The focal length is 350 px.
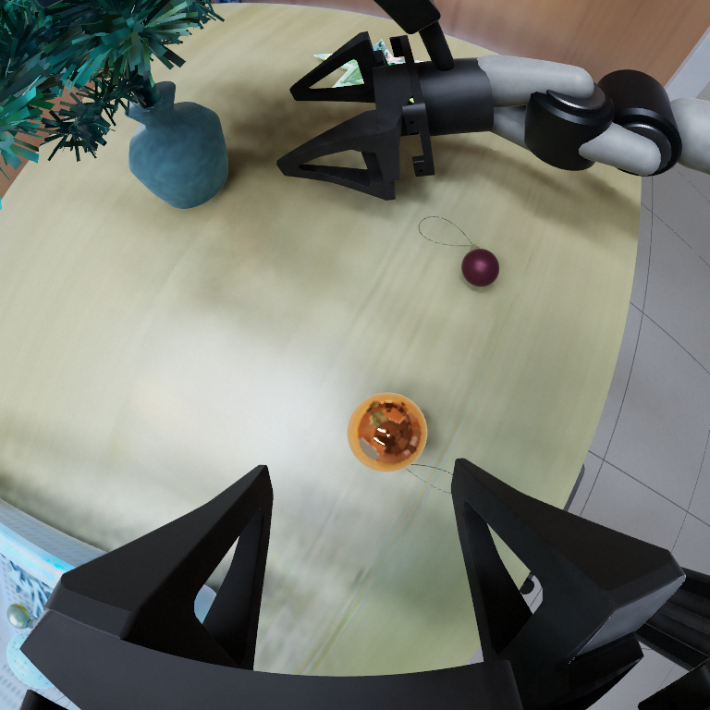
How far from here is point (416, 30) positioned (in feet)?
0.43

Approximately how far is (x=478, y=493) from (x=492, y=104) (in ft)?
0.72

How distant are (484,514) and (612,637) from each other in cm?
4.7

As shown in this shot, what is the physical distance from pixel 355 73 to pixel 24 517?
1.719 ft

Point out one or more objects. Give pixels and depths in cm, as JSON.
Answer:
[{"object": "copper ball ornament", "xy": [397, 439], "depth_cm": 17.7}, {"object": "burgundy ball ornament", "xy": [480, 263], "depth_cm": 22.0}]

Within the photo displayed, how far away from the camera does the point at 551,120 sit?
0.506 feet

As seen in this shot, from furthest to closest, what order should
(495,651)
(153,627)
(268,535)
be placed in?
(268,535)
(495,651)
(153,627)

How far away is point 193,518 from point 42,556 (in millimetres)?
140

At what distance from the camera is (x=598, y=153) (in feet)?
0.52

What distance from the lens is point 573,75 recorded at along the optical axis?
129 mm

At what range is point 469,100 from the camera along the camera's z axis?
0.17m

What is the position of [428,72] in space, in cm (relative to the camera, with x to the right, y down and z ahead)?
(4.6, -17.8, 17.0)

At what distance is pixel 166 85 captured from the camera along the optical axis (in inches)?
6.71

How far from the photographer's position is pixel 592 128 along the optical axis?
0.14 metres

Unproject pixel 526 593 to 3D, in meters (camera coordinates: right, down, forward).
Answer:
(0.415, 0.576, 0.649)

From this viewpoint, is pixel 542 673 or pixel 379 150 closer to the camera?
pixel 542 673

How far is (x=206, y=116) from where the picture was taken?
201 mm

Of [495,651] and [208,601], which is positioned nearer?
[495,651]
